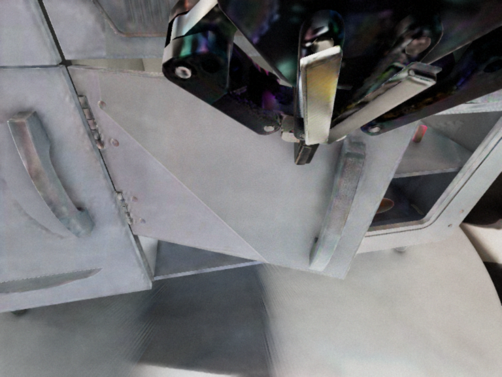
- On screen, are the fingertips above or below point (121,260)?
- In the photo, the fingertips are above point (121,260).
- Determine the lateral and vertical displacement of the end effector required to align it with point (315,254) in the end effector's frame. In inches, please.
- The alignment correction needed for point (315,254) in the gripper's own frame is 0.7 in to the right and 2.5 in down.
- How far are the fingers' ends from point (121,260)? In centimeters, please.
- I estimate 26.6 cm.
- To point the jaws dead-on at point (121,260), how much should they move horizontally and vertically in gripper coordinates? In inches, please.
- Move 7.8 in to the left and 2.6 in down.
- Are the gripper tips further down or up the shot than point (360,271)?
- The gripper tips are further up in the shot.
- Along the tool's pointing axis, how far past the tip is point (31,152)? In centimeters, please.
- 1.2 cm or so.
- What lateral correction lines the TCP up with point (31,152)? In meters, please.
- From here, 0.196 m to the left.
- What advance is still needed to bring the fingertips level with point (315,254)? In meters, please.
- Point (315,254) is 0.059 m ahead.
